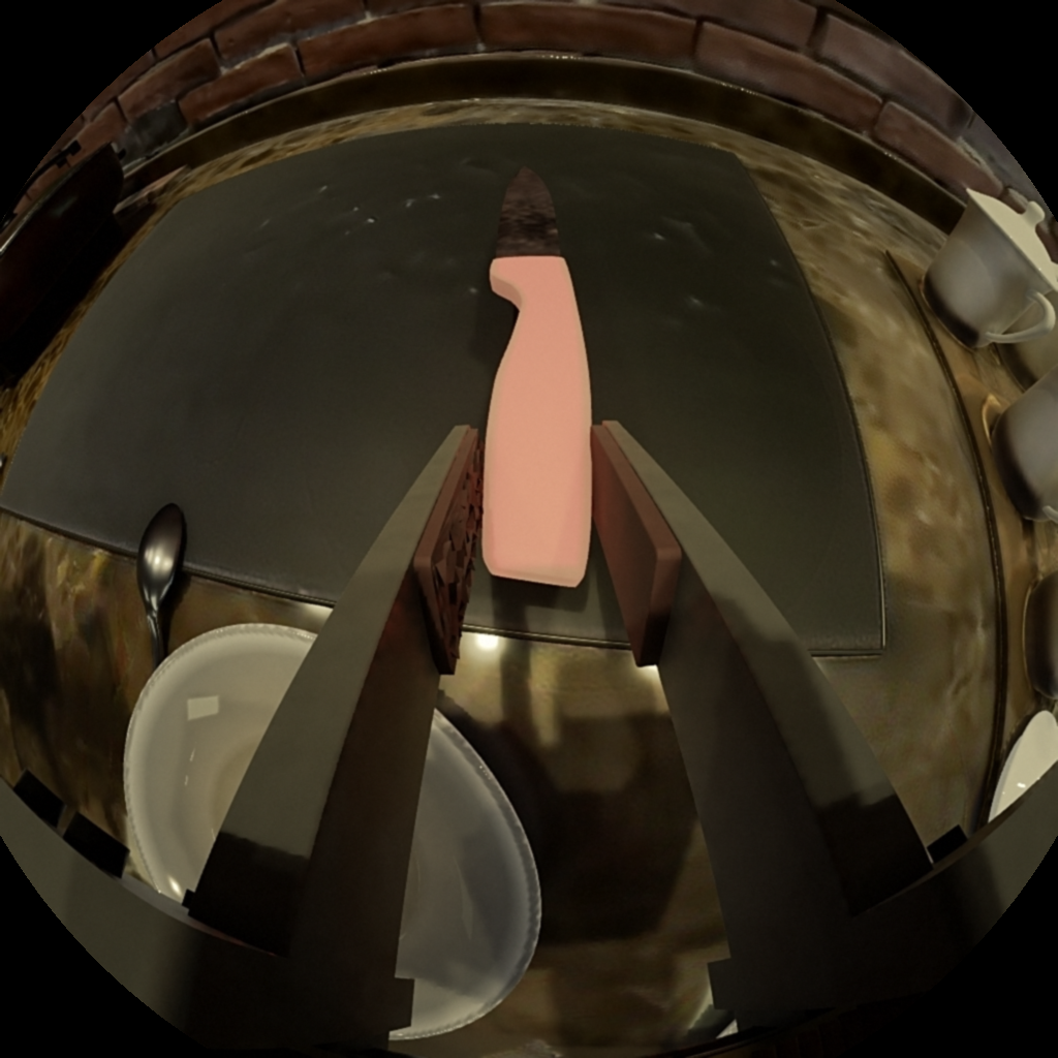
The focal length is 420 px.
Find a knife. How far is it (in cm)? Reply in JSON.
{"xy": [529, 476], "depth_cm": 9.1}
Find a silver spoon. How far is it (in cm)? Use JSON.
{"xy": [167, 533], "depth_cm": 12.6}
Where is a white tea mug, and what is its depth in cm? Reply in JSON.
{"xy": [952, 312], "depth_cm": 16.1}
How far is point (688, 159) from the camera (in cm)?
22.1
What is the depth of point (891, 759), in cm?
10.7
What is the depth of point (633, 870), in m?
0.103
